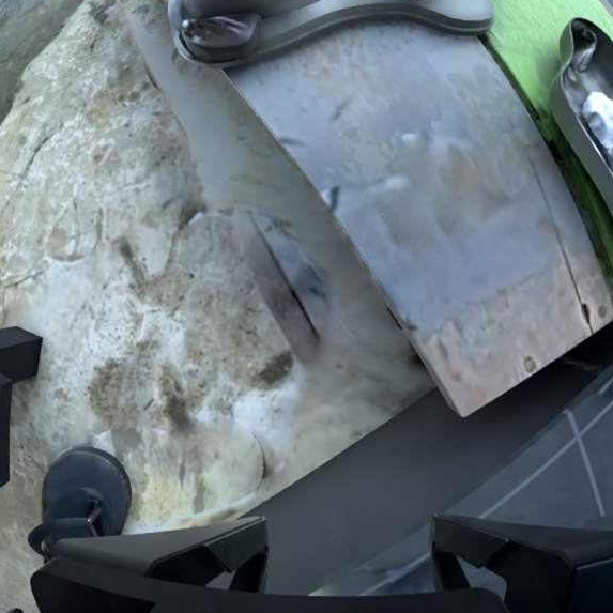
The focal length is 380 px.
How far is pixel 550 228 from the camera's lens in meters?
0.19

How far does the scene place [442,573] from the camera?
88mm

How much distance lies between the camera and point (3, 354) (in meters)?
0.27

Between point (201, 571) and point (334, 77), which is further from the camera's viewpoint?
point (334, 77)

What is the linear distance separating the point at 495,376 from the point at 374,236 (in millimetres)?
105

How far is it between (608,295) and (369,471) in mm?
224

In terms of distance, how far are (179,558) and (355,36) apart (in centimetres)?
25.8

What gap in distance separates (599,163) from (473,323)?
127 mm

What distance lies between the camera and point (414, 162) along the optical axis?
195 mm

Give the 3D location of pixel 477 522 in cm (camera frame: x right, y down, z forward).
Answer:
(4.3, 5.3, 7.7)

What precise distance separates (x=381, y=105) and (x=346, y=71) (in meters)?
0.03

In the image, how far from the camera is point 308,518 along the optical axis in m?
0.27

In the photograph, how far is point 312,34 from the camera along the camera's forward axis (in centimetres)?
18.8

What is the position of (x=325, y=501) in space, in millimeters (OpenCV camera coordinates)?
(14, 157, 278)

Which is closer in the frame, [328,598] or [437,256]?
[328,598]

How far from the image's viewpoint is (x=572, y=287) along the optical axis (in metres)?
0.19

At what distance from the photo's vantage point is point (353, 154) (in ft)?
0.64

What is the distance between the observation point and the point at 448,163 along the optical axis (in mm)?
194

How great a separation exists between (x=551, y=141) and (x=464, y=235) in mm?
98

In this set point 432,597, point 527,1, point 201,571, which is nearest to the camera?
point 432,597

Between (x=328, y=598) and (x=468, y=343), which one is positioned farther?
(x=468, y=343)

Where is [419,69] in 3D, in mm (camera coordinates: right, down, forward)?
(63, -147, 193)

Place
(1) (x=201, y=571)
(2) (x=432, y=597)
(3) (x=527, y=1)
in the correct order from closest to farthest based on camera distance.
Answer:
(2) (x=432, y=597) → (1) (x=201, y=571) → (3) (x=527, y=1)
